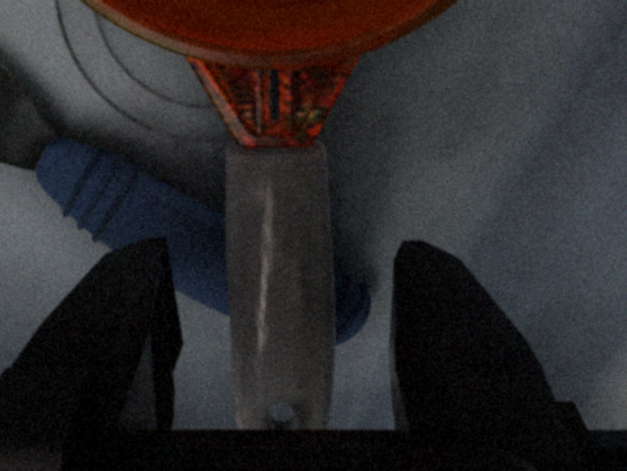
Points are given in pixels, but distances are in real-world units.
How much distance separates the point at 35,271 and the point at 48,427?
103mm

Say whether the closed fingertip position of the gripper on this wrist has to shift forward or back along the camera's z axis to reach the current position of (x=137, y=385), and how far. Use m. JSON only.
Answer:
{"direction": "back", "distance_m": 0.035}

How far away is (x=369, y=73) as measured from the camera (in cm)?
15.3

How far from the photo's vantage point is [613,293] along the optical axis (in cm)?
12.1

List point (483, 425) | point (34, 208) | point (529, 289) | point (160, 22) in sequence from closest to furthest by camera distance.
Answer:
point (483, 425) < point (160, 22) < point (529, 289) < point (34, 208)

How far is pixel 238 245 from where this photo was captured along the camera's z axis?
124 mm

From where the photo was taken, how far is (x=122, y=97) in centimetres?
15.6

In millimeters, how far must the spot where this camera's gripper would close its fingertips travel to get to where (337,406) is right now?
74

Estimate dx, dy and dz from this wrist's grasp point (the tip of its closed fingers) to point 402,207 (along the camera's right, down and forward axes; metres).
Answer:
(0.026, -0.019, 0.039)

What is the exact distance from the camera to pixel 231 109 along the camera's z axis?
0.118 metres

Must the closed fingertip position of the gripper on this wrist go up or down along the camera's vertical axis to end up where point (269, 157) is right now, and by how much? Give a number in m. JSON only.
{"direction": "up", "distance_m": 0.025}

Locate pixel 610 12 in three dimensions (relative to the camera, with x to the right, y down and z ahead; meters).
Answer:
(0.060, -0.045, 0.143)

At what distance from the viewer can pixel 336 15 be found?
4.91 inches

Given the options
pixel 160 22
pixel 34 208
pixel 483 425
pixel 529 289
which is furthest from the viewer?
pixel 34 208

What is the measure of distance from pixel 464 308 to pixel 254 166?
1.64 inches

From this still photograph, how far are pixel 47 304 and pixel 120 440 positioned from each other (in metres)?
0.101

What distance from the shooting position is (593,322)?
12.4 cm

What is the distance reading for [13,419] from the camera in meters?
0.081

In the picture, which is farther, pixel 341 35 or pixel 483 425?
pixel 341 35

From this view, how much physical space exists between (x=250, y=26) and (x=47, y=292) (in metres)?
0.092

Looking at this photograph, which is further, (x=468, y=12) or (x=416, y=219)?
(x=416, y=219)

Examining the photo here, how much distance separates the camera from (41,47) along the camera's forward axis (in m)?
0.149

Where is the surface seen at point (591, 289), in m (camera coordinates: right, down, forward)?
(0.050, 0.010, 0.127)

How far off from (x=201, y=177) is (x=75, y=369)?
0.080m

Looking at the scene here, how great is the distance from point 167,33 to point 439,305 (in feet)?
0.197

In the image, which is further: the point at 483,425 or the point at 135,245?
the point at 135,245

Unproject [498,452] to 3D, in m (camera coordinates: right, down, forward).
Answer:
(0.019, 0.023, 0.074)
